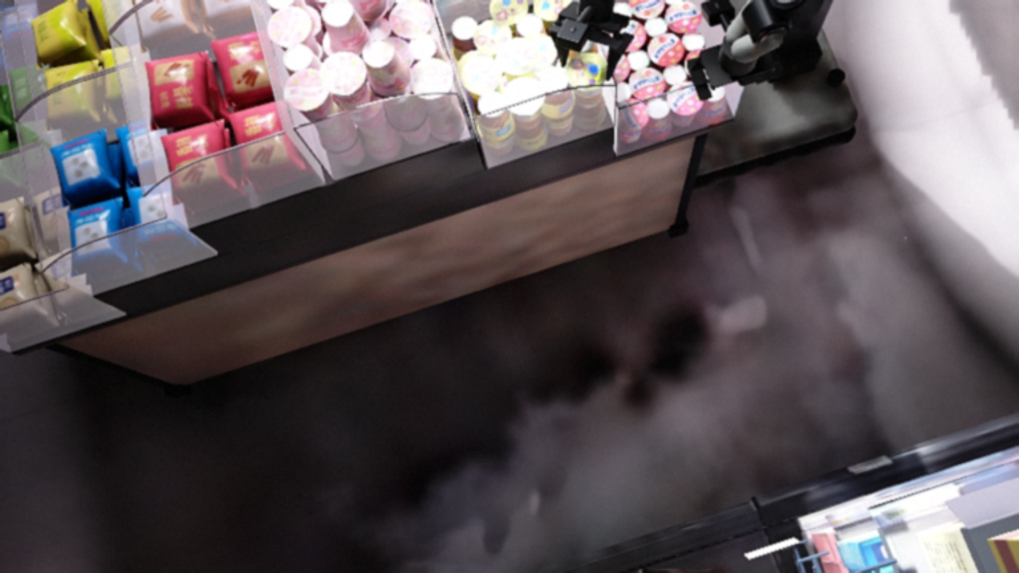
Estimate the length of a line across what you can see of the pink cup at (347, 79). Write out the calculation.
Real size ~ 6.5 cm
Opposite edges: (322, 87), (366, 74)
Size in pixels = sqrt((366 - 322)**2 + (87 - 74)**2) = 46 px
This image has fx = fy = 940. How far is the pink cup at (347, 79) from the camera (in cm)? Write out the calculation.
Depth = focal length * real size / size in pixels = 940 * 6.5 / 46 = 132.8 cm
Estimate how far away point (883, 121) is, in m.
2.546
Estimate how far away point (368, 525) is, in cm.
239.9
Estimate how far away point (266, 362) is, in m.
2.532
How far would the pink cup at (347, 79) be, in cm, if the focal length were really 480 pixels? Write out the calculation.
Depth = focal length * real size / size in pixels = 480 * 6.5 / 46 = 67.8 cm
